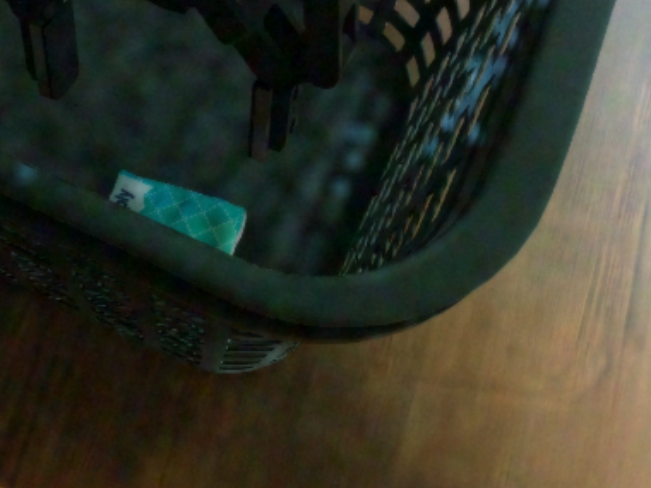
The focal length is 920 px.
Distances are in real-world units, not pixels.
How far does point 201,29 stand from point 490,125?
12.16 inches

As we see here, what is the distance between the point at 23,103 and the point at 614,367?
37.4 centimetres

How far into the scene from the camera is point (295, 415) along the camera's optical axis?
51.0 centimetres

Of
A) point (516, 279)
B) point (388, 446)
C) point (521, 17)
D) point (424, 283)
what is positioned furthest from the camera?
point (516, 279)

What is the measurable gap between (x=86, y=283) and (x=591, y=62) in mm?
215

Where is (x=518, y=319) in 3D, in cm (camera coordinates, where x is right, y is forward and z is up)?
(11.2, 55.1, -4.4)

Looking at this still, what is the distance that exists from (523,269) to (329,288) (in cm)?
34.3

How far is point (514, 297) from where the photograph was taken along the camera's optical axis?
0.56 metres

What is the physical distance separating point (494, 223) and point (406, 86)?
0.30 m

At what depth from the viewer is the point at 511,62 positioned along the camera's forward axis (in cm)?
30.8

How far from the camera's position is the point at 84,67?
1.756ft

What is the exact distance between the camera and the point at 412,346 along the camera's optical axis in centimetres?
53.5

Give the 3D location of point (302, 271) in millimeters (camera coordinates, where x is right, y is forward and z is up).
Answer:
(-13, 511, -15)

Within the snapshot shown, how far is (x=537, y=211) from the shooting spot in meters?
0.26

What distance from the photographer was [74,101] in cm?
52.6

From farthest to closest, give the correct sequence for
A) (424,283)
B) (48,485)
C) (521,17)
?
(48,485), (521,17), (424,283)

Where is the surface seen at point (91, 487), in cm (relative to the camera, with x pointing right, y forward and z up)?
(-12.3, 47.9, -12.8)

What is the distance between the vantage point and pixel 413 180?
39.1 centimetres

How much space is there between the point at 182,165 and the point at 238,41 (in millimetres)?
212

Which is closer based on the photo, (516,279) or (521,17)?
(521,17)

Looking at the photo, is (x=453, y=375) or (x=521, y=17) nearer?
(x=521, y=17)

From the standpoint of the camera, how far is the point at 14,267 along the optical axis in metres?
0.42

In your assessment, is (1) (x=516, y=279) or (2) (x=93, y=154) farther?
(1) (x=516, y=279)
